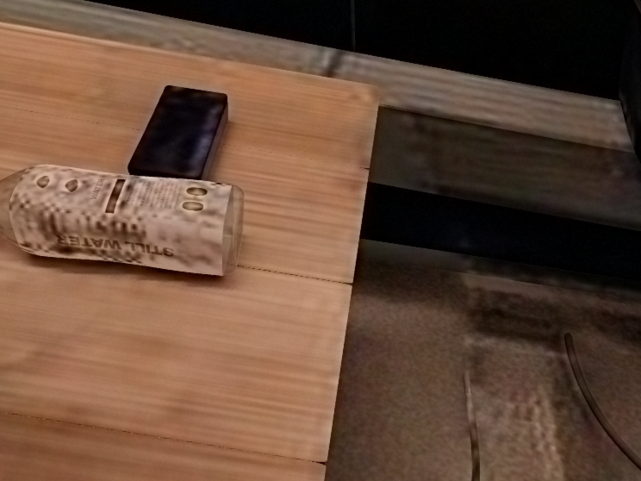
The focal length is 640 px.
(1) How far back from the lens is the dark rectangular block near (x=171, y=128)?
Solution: Around 56.9 cm
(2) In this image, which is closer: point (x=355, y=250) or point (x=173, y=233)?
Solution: Point (x=173, y=233)
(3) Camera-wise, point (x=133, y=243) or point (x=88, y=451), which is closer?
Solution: Point (x=88, y=451)
